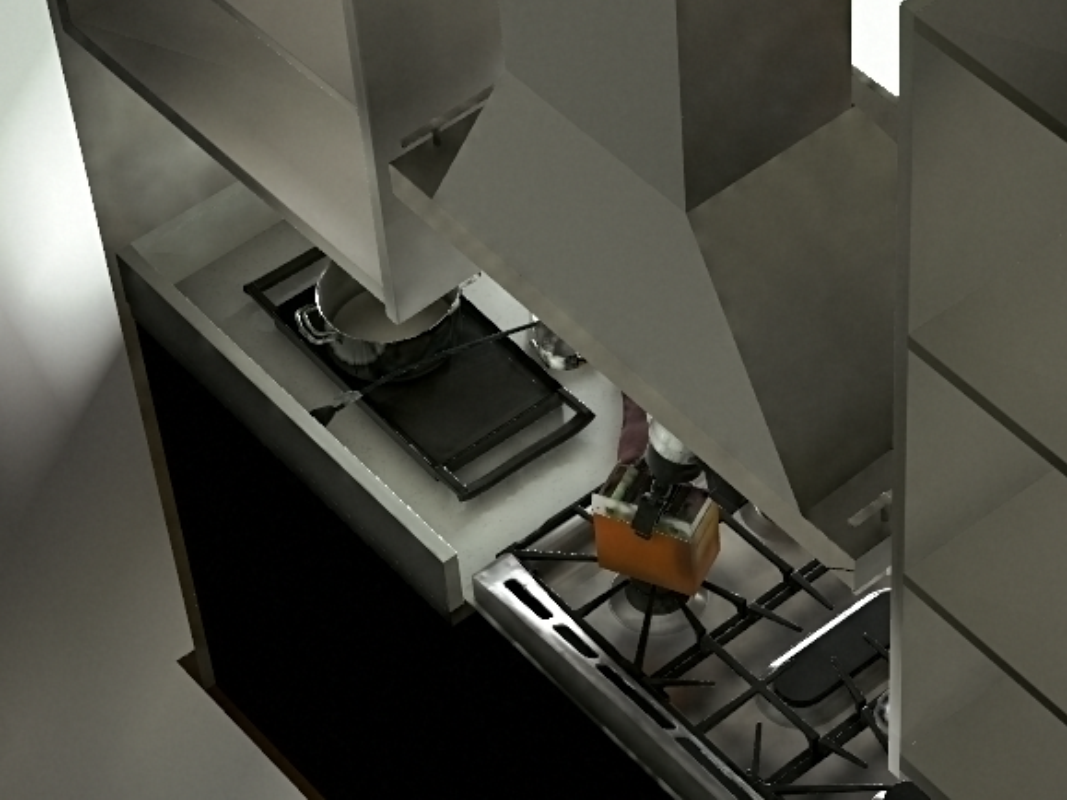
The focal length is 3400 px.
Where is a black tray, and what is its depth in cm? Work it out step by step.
Location: (437, 424)
Opposite edges: (407, 453), (544, 368)
Apparent size = √((544 - 407)² + (453 - 368)²) = 161 px
True size ≈ 22.7 cm
Depth = focal length × true size / apparent size = 3400 × 22.7 / 161 = 479.4 cm
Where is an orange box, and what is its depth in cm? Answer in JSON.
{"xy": [618, 544], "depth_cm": 429.9}
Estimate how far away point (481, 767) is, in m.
4.67
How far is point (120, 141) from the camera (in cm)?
459.1
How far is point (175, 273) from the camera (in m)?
4.79
